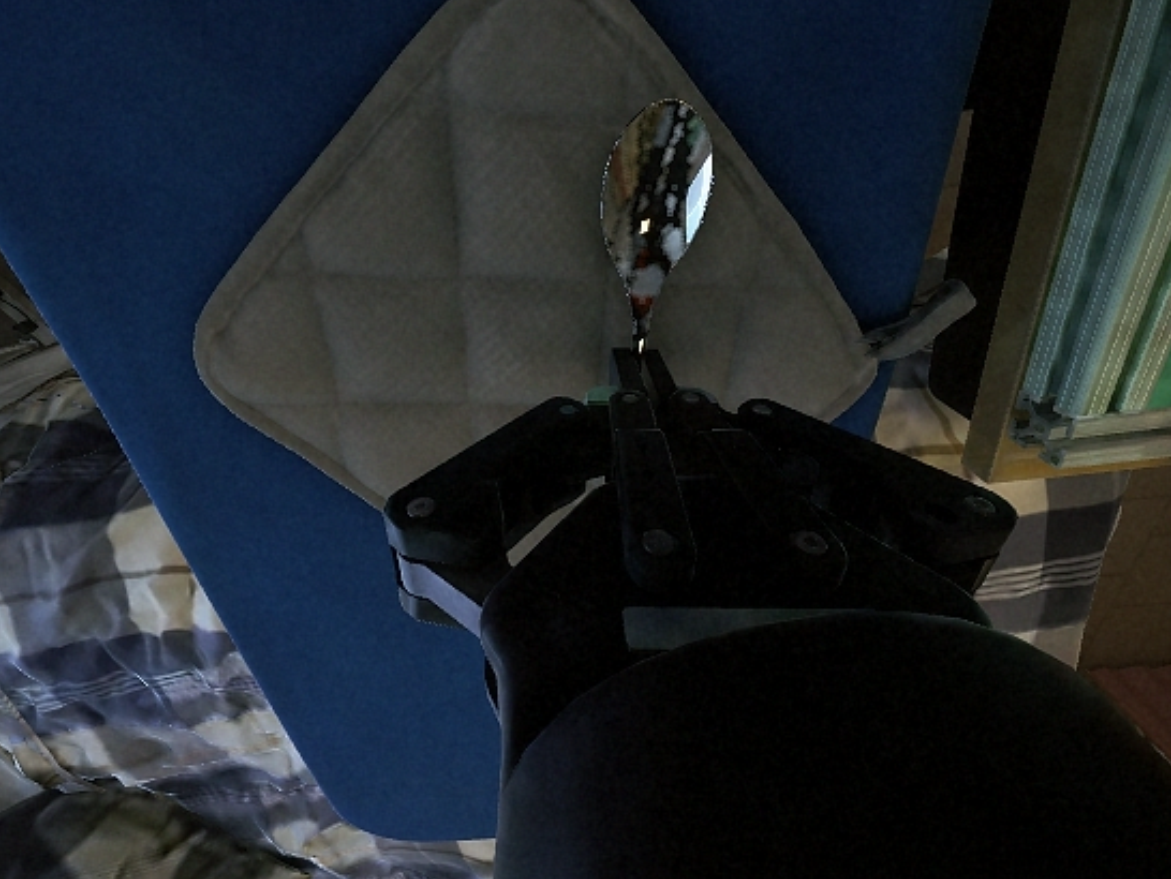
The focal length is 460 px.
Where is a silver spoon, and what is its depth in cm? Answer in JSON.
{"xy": [668, 170], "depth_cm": 13.9}
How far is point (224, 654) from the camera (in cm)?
53.1
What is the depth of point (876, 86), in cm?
15.2
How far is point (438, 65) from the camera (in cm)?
14.0
